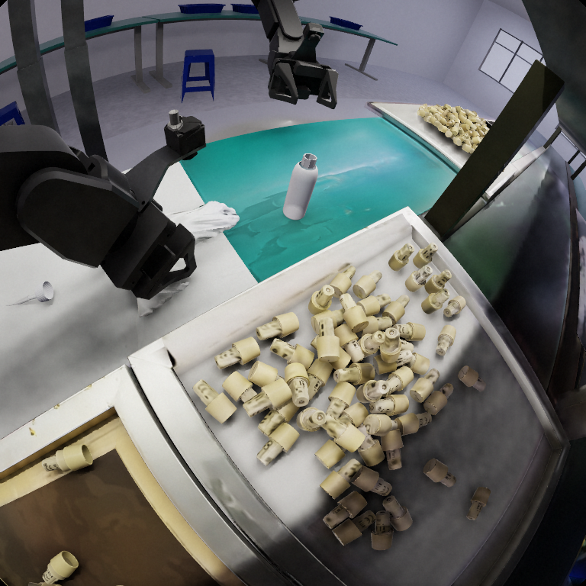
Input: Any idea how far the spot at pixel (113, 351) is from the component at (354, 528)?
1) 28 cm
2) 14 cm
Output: 1
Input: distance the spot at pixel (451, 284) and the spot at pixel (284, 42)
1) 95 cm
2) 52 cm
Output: 2
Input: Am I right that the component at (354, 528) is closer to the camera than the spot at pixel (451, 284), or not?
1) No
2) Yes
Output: 2
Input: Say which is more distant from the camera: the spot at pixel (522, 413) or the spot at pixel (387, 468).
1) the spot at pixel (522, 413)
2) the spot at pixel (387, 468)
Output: 1
